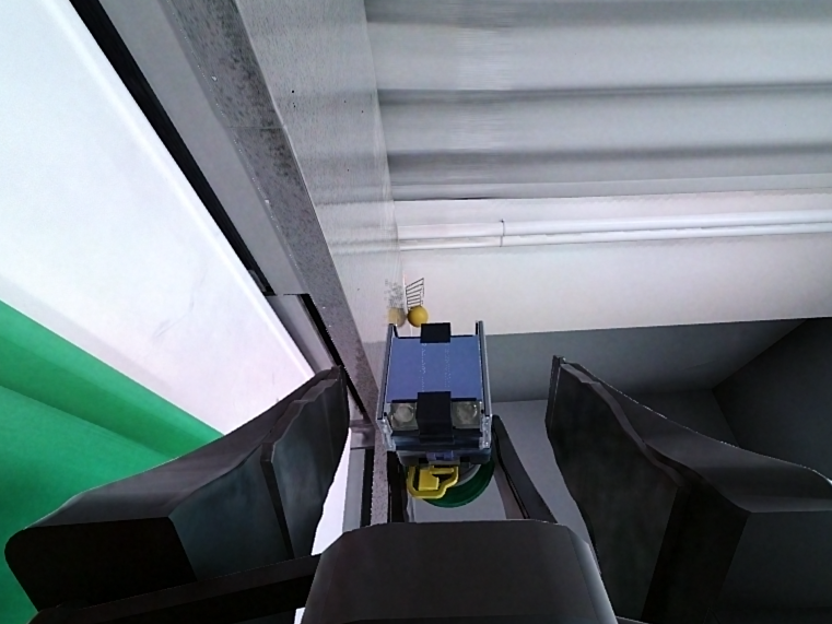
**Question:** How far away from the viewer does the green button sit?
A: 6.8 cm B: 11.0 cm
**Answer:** B: 11.0 cm

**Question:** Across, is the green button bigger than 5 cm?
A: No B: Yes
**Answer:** A: No

